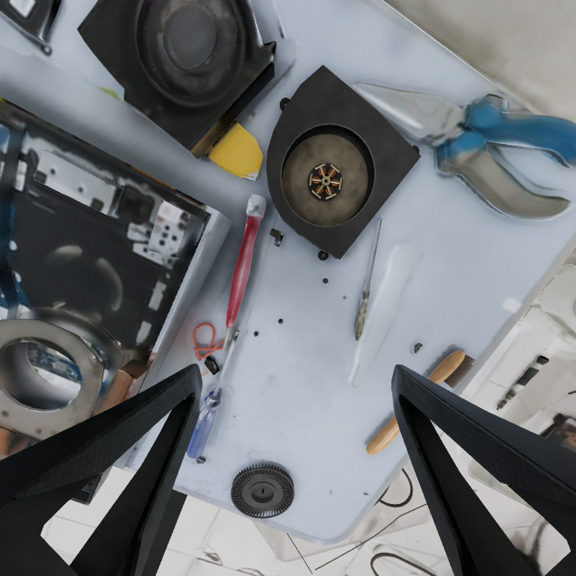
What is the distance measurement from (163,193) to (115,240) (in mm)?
41

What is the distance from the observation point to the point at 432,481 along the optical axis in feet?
0.214

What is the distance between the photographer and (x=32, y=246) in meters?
0.119

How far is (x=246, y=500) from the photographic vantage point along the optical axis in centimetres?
18.8

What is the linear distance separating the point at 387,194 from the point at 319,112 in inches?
2.58

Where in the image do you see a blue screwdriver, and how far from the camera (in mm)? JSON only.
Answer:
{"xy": [203, 425], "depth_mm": 160}

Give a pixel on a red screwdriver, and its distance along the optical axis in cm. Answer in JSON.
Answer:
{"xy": [236, 292], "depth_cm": 14.4}

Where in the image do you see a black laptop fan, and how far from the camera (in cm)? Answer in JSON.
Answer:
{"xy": [216, 59], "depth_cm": 11.8}

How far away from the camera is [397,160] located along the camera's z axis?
0.128 meters

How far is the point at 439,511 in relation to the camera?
0.062m

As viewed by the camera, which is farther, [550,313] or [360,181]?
[550,313]

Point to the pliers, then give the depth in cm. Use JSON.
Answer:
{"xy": [468, 136], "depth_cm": 12.5}

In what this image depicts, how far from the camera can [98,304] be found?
12.8 centimetres

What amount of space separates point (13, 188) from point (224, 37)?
0.147 m

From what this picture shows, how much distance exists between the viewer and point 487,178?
13.1 cm

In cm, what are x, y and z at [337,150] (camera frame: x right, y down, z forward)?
(3.4, -9.3, 13.5)

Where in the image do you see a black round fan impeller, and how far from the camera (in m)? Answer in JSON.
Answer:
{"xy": [262, 487], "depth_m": 0.189}

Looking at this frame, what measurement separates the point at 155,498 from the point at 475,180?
0.228 metres

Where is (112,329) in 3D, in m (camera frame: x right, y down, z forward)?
(-0.116, 0.027, 0.132)

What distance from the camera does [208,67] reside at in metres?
0.119

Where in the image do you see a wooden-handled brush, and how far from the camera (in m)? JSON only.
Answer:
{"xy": [454, 373], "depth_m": 0.159}

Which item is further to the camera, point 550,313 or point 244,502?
point 550,313

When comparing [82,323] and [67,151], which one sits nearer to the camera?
[67,151]
